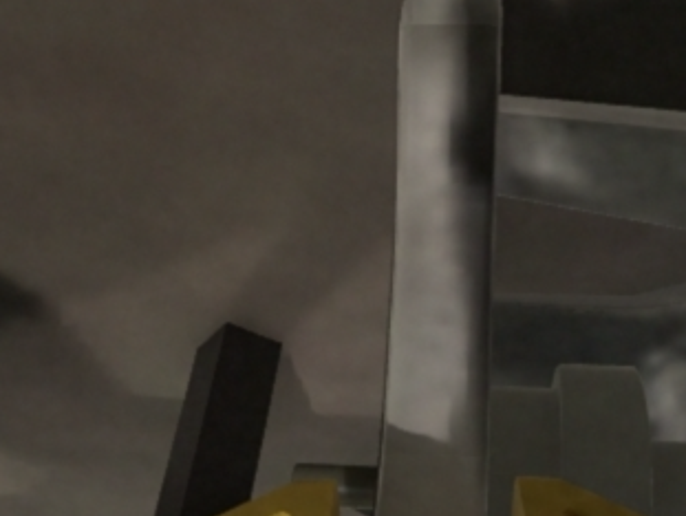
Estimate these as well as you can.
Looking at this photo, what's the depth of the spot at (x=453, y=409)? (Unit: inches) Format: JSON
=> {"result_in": 4.6}
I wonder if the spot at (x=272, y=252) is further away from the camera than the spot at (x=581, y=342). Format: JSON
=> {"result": true}
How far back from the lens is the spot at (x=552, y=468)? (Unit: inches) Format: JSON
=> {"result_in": 7.5}
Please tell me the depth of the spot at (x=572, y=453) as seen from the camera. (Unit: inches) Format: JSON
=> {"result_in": 7.3}
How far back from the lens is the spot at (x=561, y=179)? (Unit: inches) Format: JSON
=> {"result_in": 6.8}
